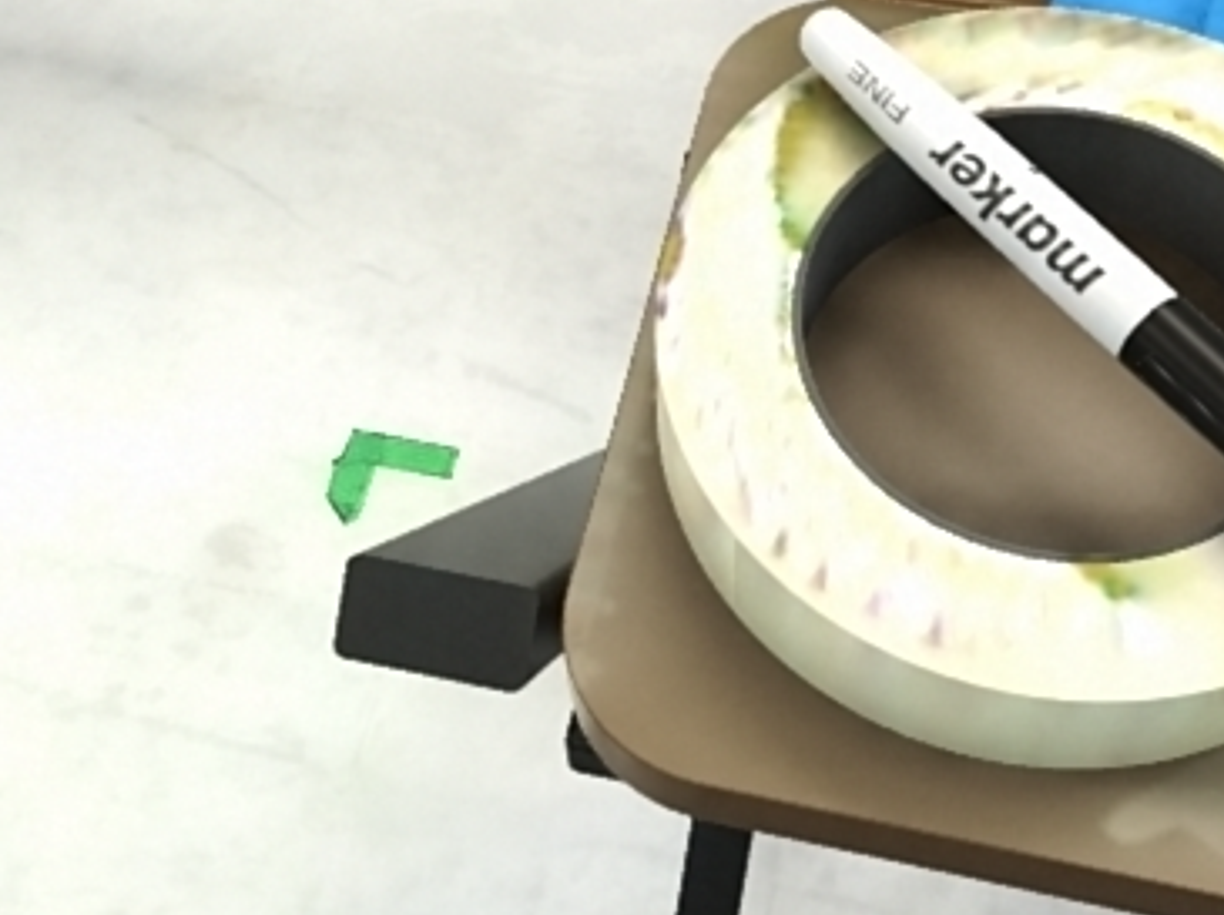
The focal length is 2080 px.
| depth at the marker near <833, 41> | 31 cm |
| the cream masking tape roll near <984, 604> observed depth | 27 cm |
